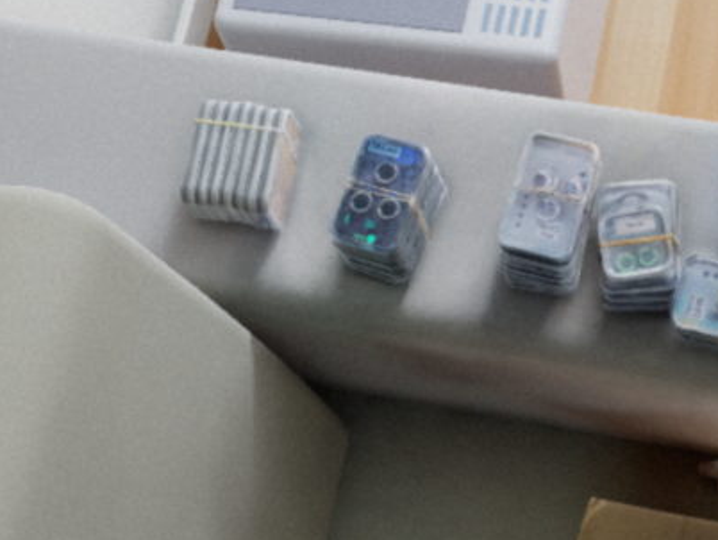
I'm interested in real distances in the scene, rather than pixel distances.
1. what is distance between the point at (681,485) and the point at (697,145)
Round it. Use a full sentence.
The vector from the point at (681,485) to the point at (697,145) has a length of 0.3 m.
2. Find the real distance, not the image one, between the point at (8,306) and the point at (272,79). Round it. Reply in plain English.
Straight-line distance, the point at (8,306) to the point at (272,79): 0.3 m.
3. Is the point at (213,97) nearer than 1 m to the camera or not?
no
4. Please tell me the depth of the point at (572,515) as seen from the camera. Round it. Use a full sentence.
The estimated depth of the point at (572,515) from the camera is 1.8 m.
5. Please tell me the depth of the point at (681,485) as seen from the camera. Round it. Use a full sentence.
The depth of the point at (681,485) is 1.8 m.
